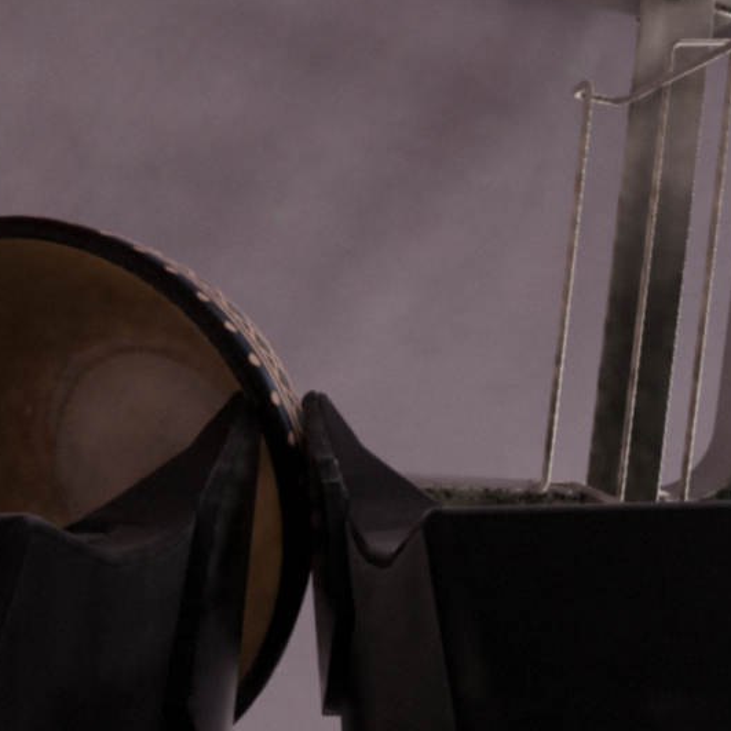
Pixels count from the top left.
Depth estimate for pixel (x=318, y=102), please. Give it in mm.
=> 294 mm
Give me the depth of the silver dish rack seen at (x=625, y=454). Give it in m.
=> 0.231 m
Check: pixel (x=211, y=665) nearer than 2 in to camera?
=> no
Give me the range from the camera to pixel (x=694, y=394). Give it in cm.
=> 20.2 cm
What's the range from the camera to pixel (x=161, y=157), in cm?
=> 29.0 cm
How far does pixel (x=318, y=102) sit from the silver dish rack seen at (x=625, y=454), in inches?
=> 7.5 in
